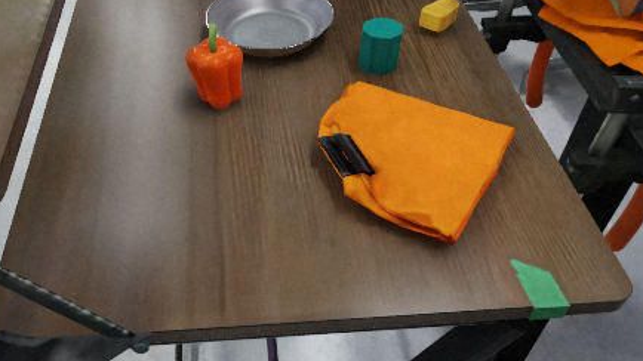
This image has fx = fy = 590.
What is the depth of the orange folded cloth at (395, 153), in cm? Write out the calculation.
Physical size ≈ 14.2 cm
Edges: (320, 125), (487, 188)
Size in pixels = sqrt((487 - 320)^2 + (188 - 125)^2) = 178 px
Distance from the camera = focal length * physical size / size in pixels = 590 * 14.2 / 178 = 47.1 cm
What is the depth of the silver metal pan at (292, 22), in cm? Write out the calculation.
Physical size ≈ 13.4 cm
Edges: (207, 9), (328, 28)
Size in pixels = sqrt((328 - 207)^2 + (28 - 9)^2) = 122 px
Distance from the camera = focal length * physical size / size in pixels = 590 * 13.4 / 122 = 64.8 cm
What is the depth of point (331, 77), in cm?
58.9
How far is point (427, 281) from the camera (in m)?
0.42
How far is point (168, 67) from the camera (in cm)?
61.5
